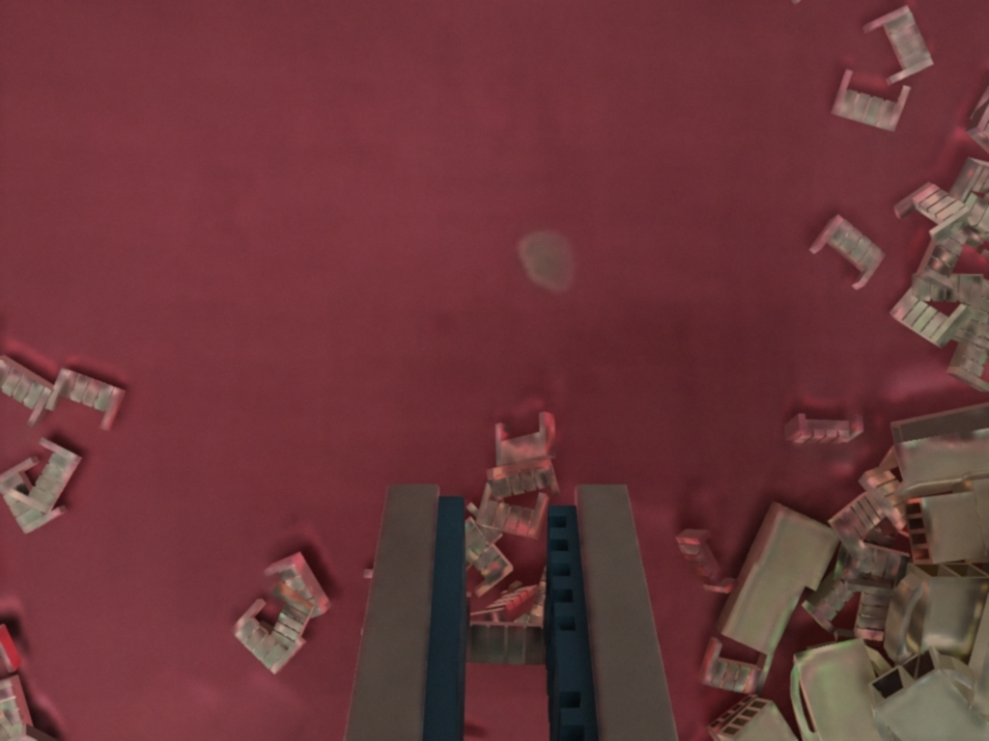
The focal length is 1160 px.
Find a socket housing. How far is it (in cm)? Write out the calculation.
Location: (801, 556)
Opposite edges: (747, 646), (807, 517)
Apparent size = √((807 − 747)² + (646 − 517)²) = 142 px
Physical size ≈ 2.5 cm
Distance from the camera = focal length × physical size ÷ apparent size = 1160 × 2.5 ÷ 142 = 20.4 cm
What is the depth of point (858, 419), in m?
0.20
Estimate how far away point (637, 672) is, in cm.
10.9
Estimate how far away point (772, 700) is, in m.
0.20
